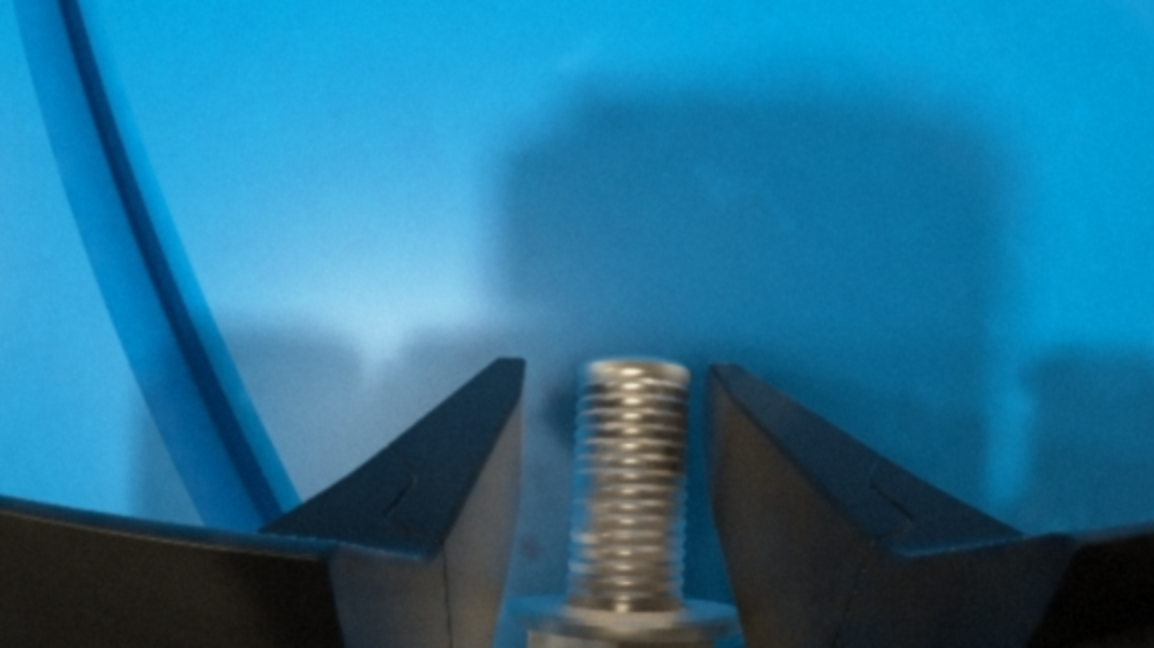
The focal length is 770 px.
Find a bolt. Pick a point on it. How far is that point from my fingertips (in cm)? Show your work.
Where the fingertips would meet: at (614, 394), depth ≈ 11.1 cm
Bolt: at (639, 395), depth ≈ 10.0 cm
Ahead = object depth − fingertip depth = 10.0 − 11.1 = -1.1 cm
Right of the fingertips ≈ 0.2 cm
Down from the fingertips ≈ -0.1 cm
Distance = √(ahead² + right² + down²) = √((-1.1)² + 0.2² + (-0.1)²) = 1.1 cm
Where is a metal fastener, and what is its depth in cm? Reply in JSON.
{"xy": [703, 621], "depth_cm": 8.6}
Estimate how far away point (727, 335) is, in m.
0.12
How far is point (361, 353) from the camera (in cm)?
11.7
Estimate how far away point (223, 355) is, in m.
0.12
